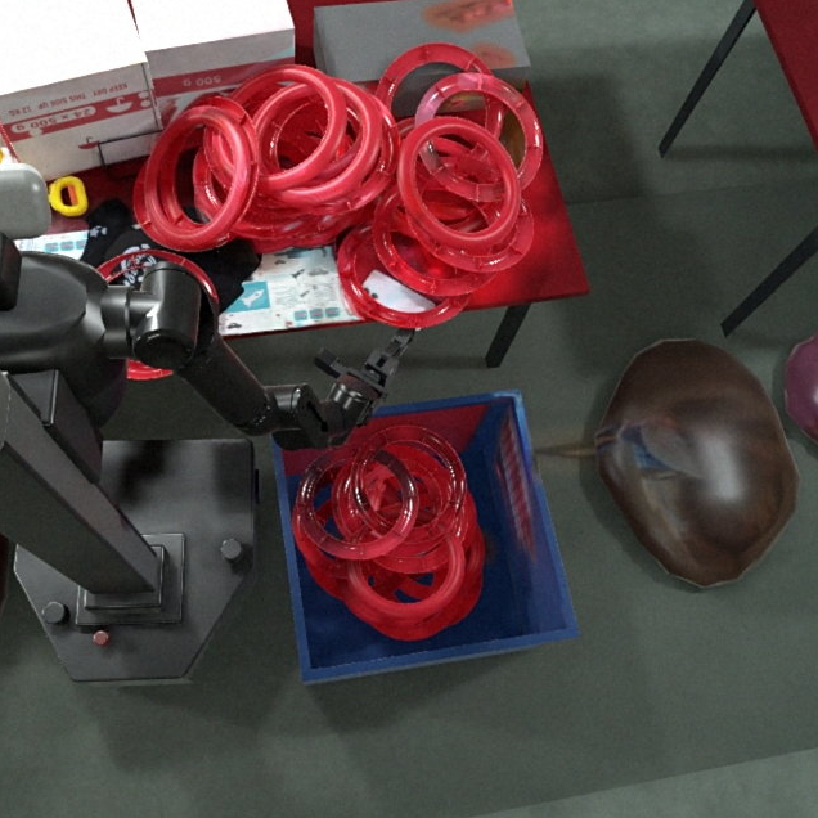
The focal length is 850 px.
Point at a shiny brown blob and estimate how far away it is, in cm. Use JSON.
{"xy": [665, 435], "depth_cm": 245.8}
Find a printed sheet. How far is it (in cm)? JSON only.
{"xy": [287, 295], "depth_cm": 186.9}
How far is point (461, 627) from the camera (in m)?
2.36
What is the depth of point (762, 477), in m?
2.45
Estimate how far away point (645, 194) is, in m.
2.93
